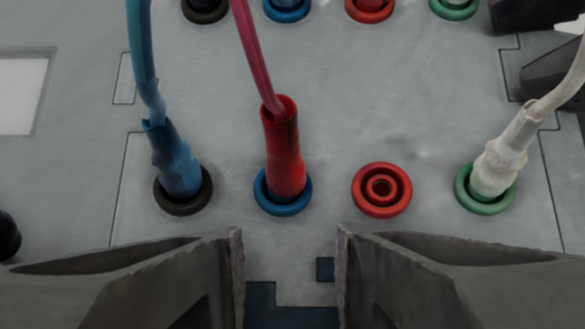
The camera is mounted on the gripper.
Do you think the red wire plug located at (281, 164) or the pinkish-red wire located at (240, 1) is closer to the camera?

the pinkish-red wire

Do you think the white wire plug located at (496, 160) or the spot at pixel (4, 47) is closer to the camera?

the white wire plug located at (496, 160)

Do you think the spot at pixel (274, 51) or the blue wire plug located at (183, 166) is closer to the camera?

the blue wire plug located at (183, 166)

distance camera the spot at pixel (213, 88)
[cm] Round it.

15 cm

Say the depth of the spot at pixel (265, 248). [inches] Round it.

5 in

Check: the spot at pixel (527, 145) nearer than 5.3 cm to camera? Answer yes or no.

no

